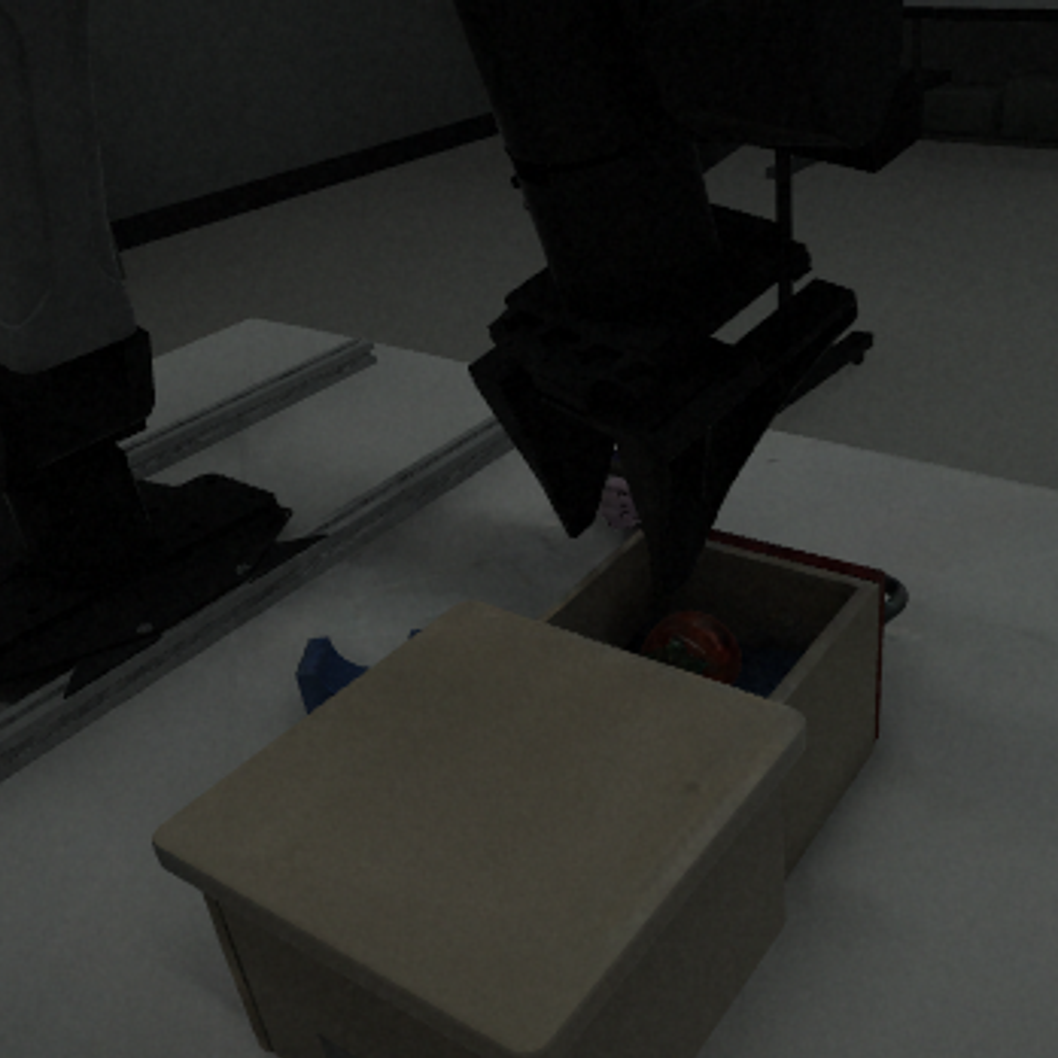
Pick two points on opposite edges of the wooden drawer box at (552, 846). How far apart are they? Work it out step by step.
Real size ≈ 19.9 cm
Edge pixels: (152, 846), (783, 846)
Apparent size = 783 - 152 = 631 px
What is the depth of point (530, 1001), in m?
0.288
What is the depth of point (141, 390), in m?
0.589
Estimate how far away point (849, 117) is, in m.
0.298
